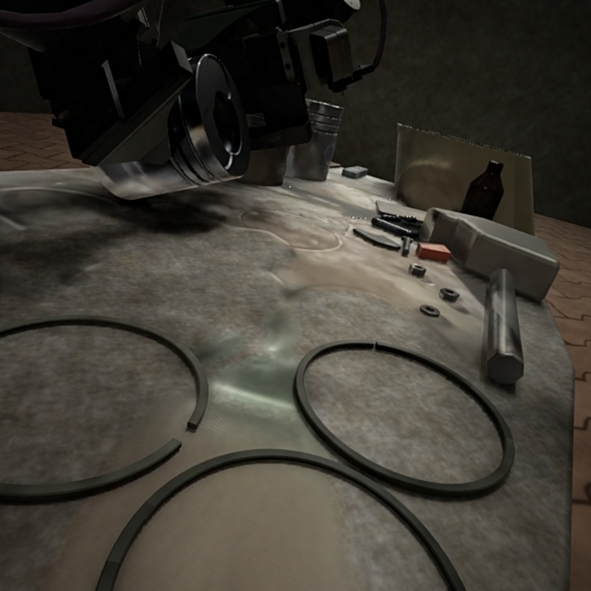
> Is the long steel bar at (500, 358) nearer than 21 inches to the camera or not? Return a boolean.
True
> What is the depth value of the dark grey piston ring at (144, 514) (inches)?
The depth is 5.5 inches.
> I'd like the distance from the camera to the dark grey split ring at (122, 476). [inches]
Roughly 5.9 inches from the viewpoint.
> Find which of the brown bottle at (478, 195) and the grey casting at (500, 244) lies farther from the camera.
The brown bottle, it's more distant.
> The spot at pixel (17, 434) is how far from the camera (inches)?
Around 6.3 inches.
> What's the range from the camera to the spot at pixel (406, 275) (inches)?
Roughly 16.4 inches from the viewpoint.
